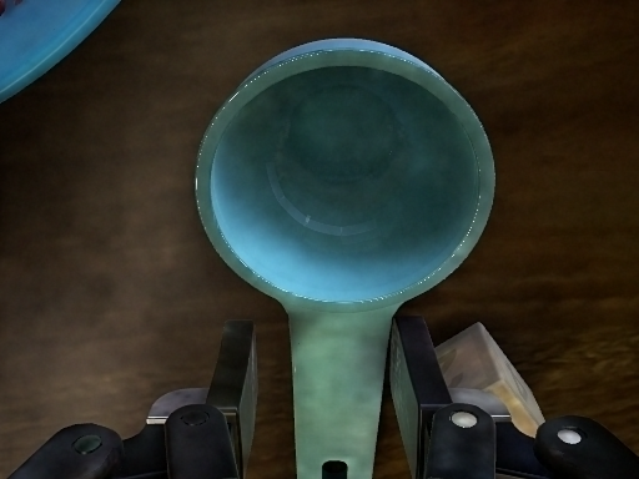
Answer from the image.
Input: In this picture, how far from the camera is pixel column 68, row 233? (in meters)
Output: 0.197
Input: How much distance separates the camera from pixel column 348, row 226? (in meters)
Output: 0.188
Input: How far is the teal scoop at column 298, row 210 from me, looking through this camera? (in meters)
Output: 0.187
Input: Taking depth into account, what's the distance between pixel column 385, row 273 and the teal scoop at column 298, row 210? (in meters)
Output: 0.028
